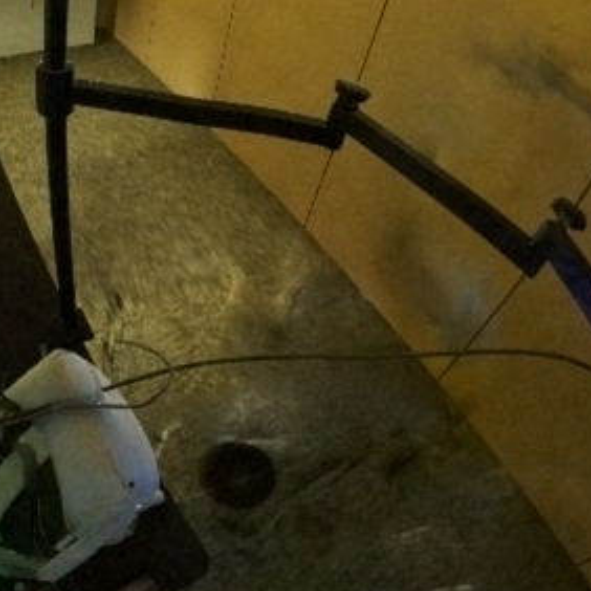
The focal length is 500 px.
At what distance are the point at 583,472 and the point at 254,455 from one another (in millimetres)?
1074

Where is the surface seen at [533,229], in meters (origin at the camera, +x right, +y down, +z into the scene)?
(0.701, -0.201, 1.357)

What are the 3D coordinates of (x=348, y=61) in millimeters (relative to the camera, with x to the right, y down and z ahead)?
(209, -865, 1716)

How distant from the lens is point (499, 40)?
1.240 m

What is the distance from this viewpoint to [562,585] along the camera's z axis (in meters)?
1.371

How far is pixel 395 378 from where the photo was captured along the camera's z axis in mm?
1786

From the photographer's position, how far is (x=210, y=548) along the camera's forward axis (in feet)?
3.953

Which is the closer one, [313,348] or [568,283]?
[568,283]

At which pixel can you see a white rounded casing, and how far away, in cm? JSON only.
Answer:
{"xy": [95, 447], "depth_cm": 36.4}

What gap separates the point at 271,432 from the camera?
1500 mm

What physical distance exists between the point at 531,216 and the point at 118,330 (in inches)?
53.17

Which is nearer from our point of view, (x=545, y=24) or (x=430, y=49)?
(x=545, y=24)

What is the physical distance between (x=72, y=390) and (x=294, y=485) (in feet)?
3.736

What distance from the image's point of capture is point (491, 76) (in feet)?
4.283

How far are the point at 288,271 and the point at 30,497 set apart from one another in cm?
168.6

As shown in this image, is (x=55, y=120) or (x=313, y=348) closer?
(x=55, y=120)

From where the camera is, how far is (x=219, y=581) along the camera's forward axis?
1148 mm

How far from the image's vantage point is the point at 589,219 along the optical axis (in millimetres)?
1202
